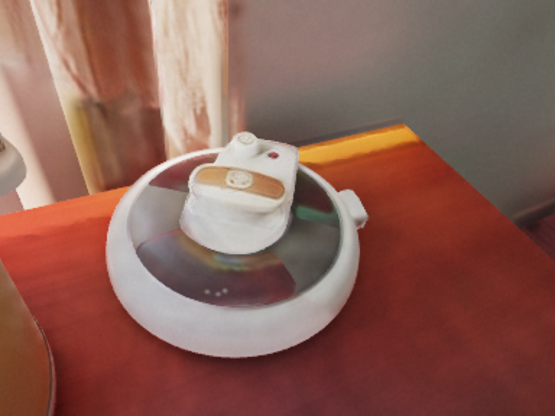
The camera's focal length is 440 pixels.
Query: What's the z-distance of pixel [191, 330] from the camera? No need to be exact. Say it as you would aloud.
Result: thirty-eight centimetres
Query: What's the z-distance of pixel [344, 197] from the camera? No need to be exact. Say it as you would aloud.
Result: fifty-one centimetres
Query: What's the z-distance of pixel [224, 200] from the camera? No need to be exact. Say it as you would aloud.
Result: forty-one centimetres
